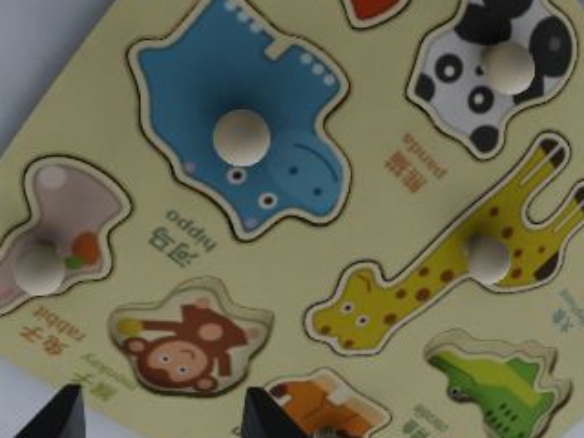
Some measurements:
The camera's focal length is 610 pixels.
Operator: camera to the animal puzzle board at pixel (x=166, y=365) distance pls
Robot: 6.7 inches.
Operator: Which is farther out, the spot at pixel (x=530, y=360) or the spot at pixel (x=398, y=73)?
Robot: The spot at pixel (x=530, y=360).
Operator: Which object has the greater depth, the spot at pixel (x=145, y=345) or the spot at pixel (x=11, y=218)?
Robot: The spot at pixel (x=145, y=345).
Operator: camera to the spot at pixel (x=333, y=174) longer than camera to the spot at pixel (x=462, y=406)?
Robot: No.
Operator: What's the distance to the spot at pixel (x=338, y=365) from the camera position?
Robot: 7.1 inches.
